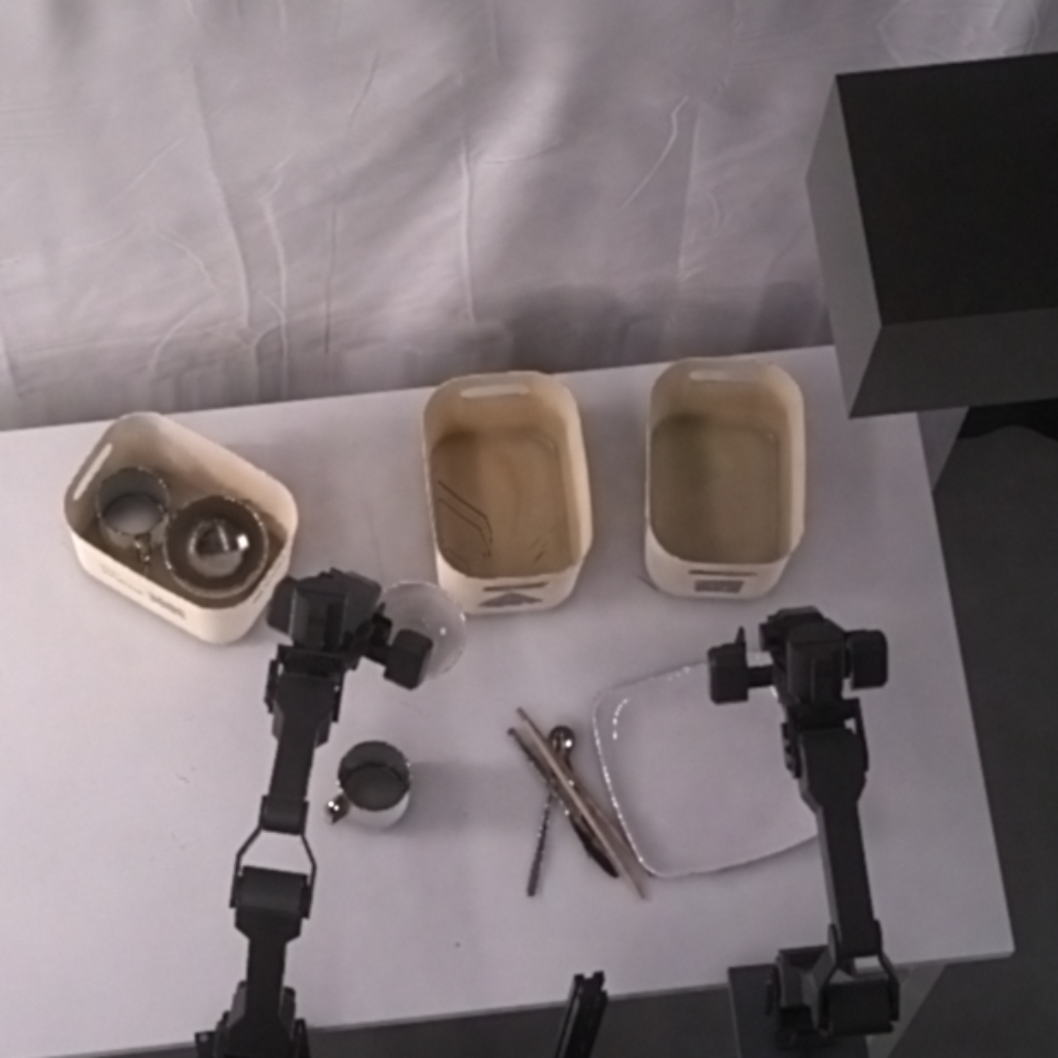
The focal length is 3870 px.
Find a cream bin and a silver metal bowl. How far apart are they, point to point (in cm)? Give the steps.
Cream bin: pixel (498, 504), depth: about 450.2 cm
Silver metal bowl: pixel (219, 529), depth: about 447.2 cm
Offset across the image: about 32.5 cm
Depth offset = 450.2 - 447.2 = 3.0 cm
Distance = sqrt(offset across the image^2 + depth offset^2) = sqrt(32.5^2 + 3.0^2) = 32.6 cm
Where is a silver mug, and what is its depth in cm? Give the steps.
Pixel: (143, 496)
Edges: (132, 466), (132, 555)
Size in the image = 555 - 466 = 89 px
Real size: about 10.5 cm
Depth = focal length * real size / size in the image = 3870 * 10.5 / 89 = 456.6 cm
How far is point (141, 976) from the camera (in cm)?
430.7
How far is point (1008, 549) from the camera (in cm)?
528.4
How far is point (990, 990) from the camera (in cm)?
506.5
